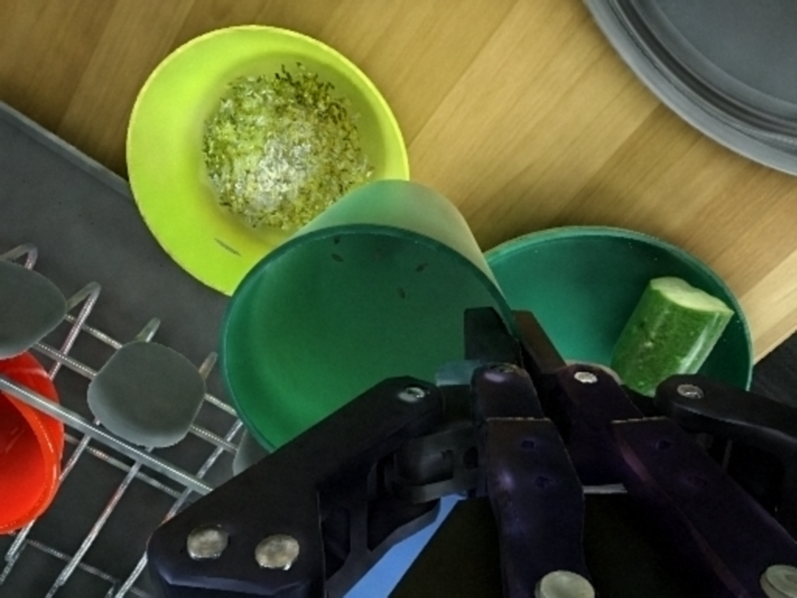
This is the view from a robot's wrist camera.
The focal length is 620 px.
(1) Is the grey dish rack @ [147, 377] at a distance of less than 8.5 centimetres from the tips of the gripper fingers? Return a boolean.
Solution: false
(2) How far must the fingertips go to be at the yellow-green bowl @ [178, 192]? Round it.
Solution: My estimate: 19 centimetres.
